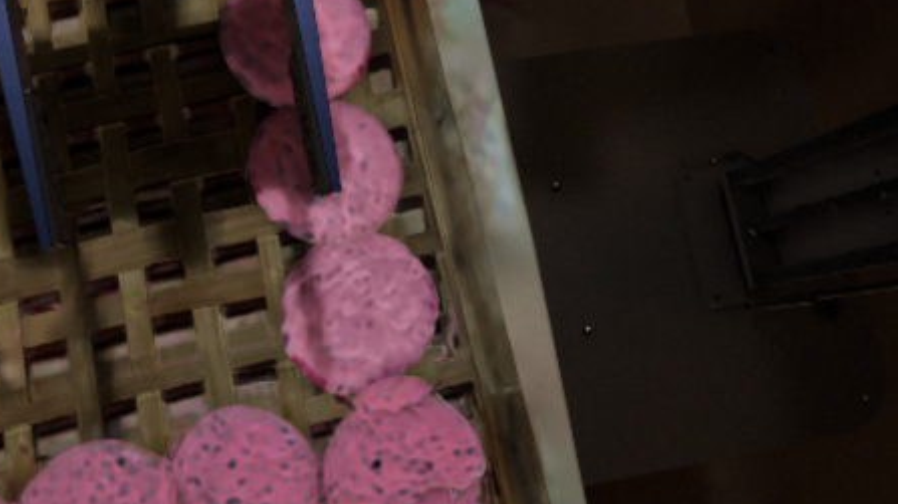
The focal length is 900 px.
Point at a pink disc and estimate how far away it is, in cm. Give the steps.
Position in the image: (364, 304)
Endpoints: (281, 330), (437, 298)
Size in pixels = sqrt((437 - 281)^2 + (330 - 298)^2) = 159 px
True size ≈ 8.4 cm
Distance = focal length * true size / size in pixels = 900 * 8.4 / 159 = 47.5 cm
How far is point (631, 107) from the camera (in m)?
1.132
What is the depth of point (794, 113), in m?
1.153
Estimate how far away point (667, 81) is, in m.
1.144
